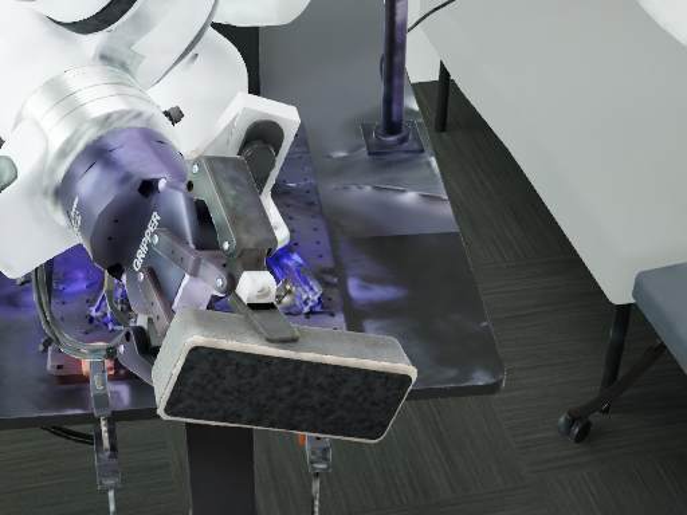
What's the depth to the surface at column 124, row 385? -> 1.32 m
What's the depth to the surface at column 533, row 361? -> 2.54 m
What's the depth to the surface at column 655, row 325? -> 2.07 m
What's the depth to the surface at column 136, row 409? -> 1.29 m
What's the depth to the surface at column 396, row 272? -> 1.47 m
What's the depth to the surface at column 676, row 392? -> 2.48 m
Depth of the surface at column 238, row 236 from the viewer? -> 0.65 m
